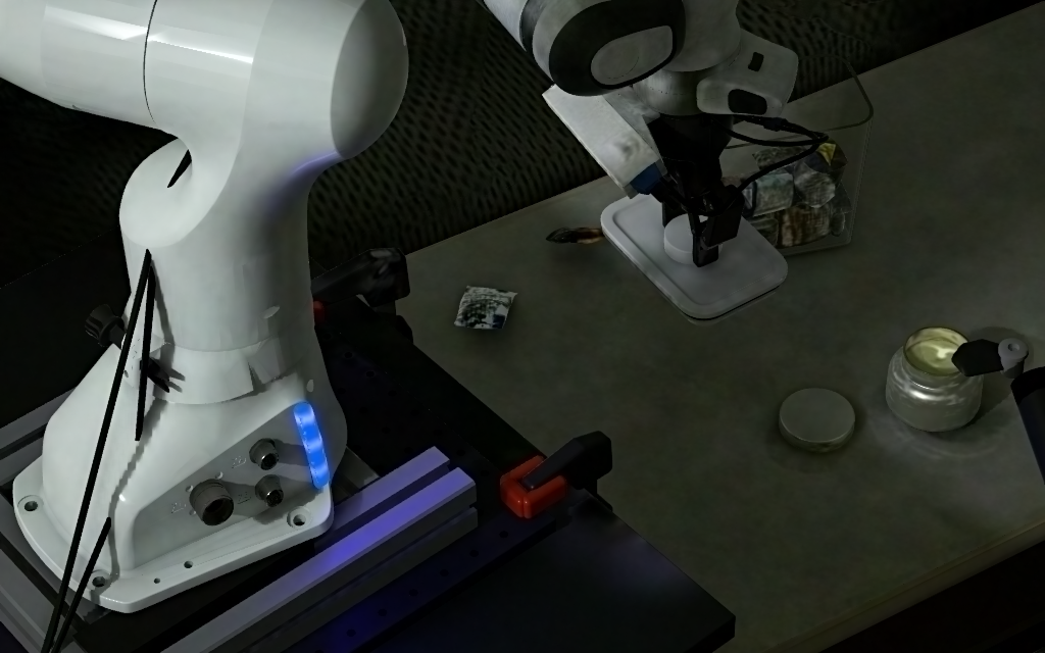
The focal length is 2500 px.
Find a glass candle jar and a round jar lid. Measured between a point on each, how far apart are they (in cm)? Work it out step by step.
Glass candle jar: pixel (913, 373), depth ≈ 209.4 cm
Round jar lid: pixel (820, 416), depth ≈ 211.9 cm
Gap in the image plane ≈ 8.3 cm
Depth gap = 211.9 - 209.4 = 2.5 cm
Total distance = sqrt(gap in the image plane^2 + depth gap^2) = sqrt(8.3^2 + 2.5^2) = 8.7 cm
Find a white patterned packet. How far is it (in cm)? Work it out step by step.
Position in the image: (477, 305)
Opposite edges: (459, 305), (508, 311)
Size in pixels = sqrt((508 - 459)^2 + (311 - 305)^2) = 49 px
True size ≈ 4.4 cm
Distance from the camera = focal length * true size / size in pixels = 2500 * 4.4 / 49 = 224.5 cm
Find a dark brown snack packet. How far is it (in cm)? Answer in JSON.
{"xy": [574, 238], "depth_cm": 224.7}
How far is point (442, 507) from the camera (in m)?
1.62
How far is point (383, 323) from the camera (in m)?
1.82
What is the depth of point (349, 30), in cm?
134.4
